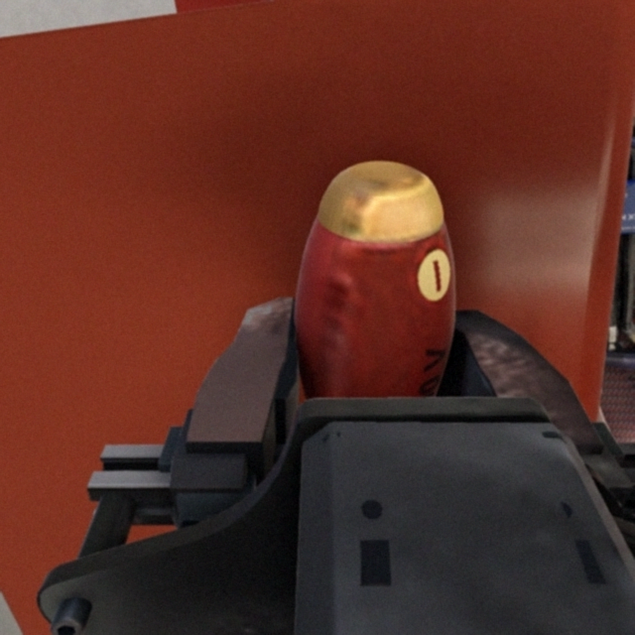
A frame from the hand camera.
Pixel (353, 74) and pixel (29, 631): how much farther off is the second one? 167 mm
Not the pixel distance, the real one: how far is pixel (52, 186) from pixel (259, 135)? 68 mm
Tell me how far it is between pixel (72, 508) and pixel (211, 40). 194 mm
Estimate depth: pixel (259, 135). 153 mm
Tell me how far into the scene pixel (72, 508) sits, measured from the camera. 248 mm
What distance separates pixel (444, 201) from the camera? 149 mm
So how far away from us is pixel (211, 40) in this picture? 145 mm
